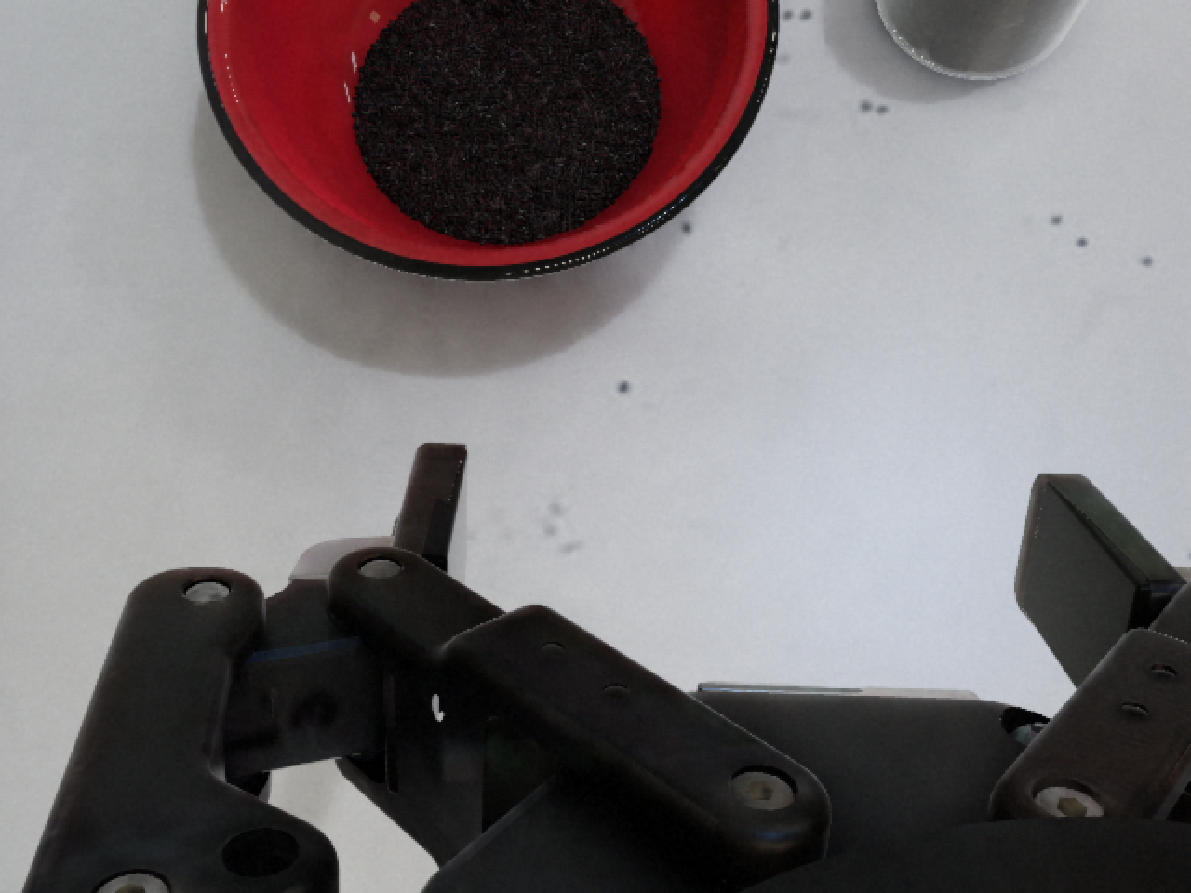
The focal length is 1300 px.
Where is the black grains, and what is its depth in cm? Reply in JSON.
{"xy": [497, 138], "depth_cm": 39.4}
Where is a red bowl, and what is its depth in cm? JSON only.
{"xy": [304, 144], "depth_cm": 37.9}
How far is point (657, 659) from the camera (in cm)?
36.9
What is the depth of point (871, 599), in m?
0.373
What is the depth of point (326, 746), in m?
0.148
